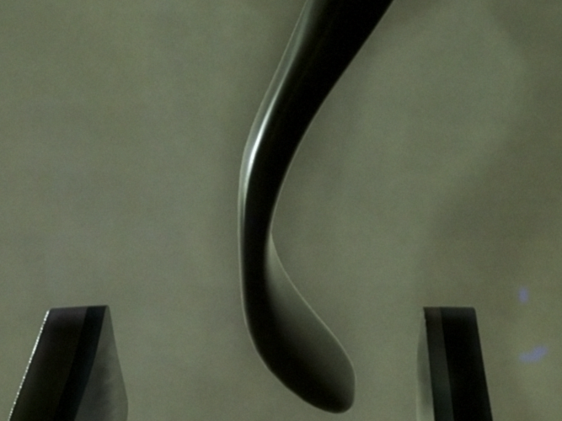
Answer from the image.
In camera coordinates, pixel (505, 365) has a depth of 22 cm.
In camera coordinates, pixel (364, 36) has a depth of 14 cm.
In camera coordinates, pixel (517, 119) has a depth of 20 cm.
In camera coordinates, pixel (220, 13) has a depth of 19 cm.
In camera coordinates, pixel (76, 104) has a depth of 20 cm.
In camera coordinates, pixel (96, 389) has a depth of 12 cm.
The camera sees pixel (196, 336) at a depth of 22 cm.
Measured point to point, pixel (220, 13) and pixel (96, 389) are 10 cm apart.
